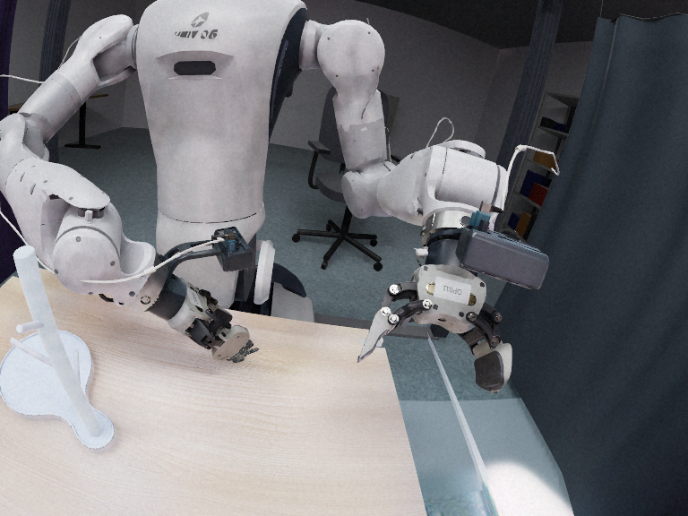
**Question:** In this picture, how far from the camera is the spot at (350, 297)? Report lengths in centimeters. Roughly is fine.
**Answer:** 181

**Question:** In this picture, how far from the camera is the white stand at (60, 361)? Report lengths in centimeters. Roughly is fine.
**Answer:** 22

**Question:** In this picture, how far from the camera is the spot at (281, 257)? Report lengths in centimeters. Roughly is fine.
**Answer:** 203

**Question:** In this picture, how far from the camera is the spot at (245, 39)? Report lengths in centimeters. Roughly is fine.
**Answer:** 40

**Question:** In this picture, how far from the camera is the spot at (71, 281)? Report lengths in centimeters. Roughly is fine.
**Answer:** 24

